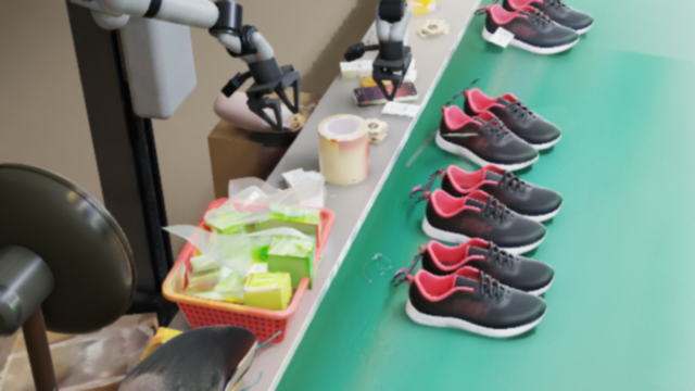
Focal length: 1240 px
Would you say the surface at (282,365) or the white tag located at (404,110) is farther from the camera?
white tag located at (404,110)
From this vantage point, how far off is the surface at (387,142)? I need it in metres. A rough figure will do. Leave out the unit.
2.8
Let me know the depth of the surface at (556,21). I need it in metres. A rough figure will do. Leave out the unit.
3.2
How much distance separates the camera from the surface at (353,149)? I need it in metres. A rough figure will do. Leave out the unit.
2.6
